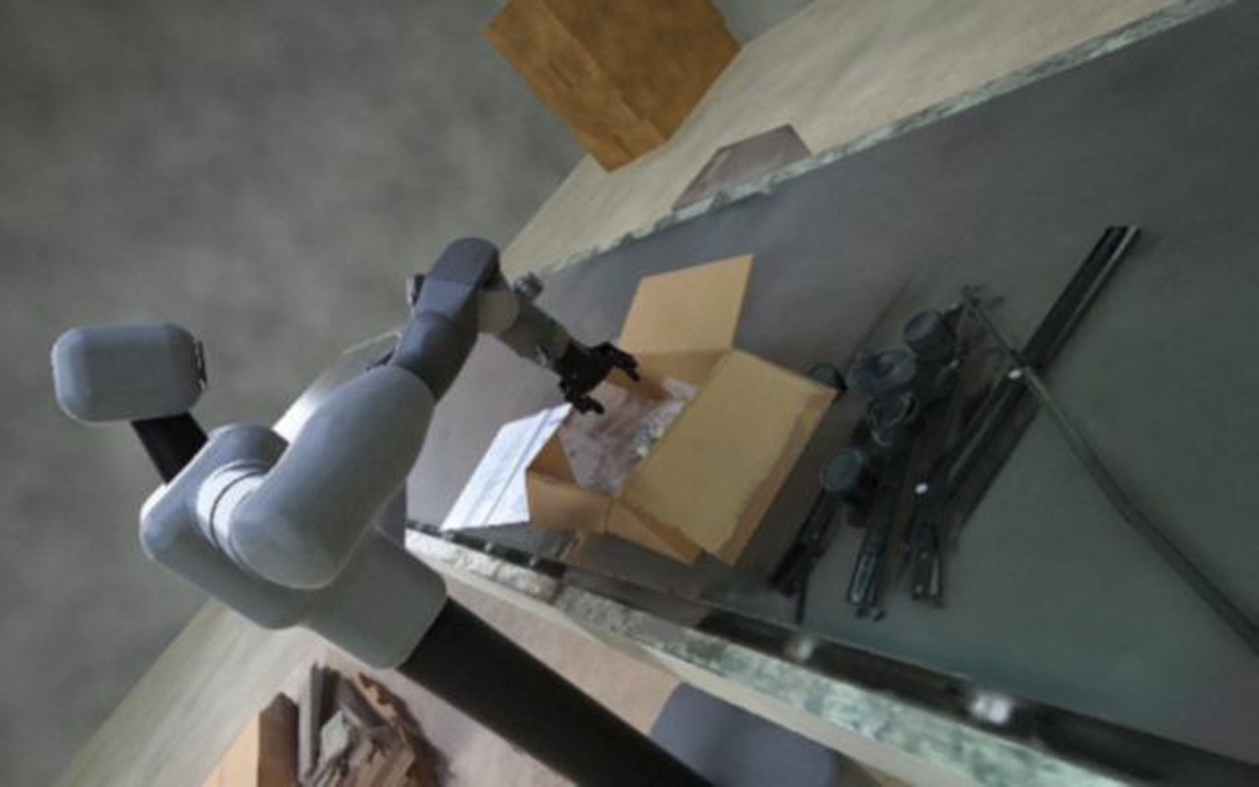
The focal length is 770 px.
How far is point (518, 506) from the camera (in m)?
1.388
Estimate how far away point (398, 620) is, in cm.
105.0
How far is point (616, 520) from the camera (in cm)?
98.5
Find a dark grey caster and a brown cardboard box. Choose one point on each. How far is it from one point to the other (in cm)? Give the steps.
Dark grey caster: pixel (935, 341), depth ~ 81.2 cm
Brown cardboard box: pixel (732, 477), depth ~ 84.9 cm
Difference in the image plane ~ 25.7 cm
Depth difference = 84.9 - 81.2 = 3.7 cm
Total distance = sqrt(difference in the image plane**2 + depth difference**2) = sqrt(25.7**2 + 3.7**2) = 26.0 cm
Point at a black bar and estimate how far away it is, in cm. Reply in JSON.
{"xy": [968, 451], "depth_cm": 72.3}
